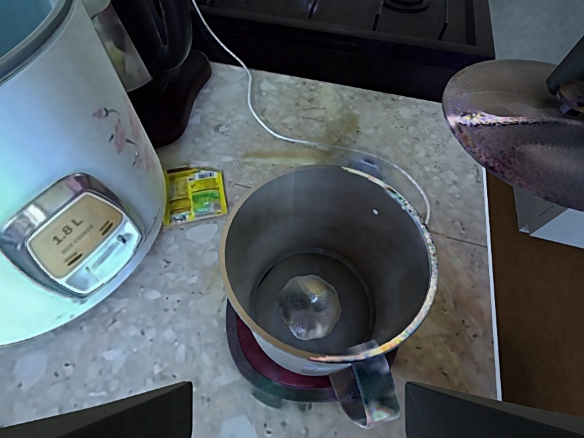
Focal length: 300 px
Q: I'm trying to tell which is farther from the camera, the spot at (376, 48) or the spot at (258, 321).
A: spot at (376, 48)
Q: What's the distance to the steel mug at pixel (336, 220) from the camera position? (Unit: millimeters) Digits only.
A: 249
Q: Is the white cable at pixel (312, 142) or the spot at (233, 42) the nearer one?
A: white cable at pixel (312, 142)
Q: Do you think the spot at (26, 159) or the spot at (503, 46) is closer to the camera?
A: spot at (26, 159)
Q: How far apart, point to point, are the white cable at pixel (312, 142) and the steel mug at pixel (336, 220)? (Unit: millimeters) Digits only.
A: 165
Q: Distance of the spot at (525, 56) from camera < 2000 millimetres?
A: Yep
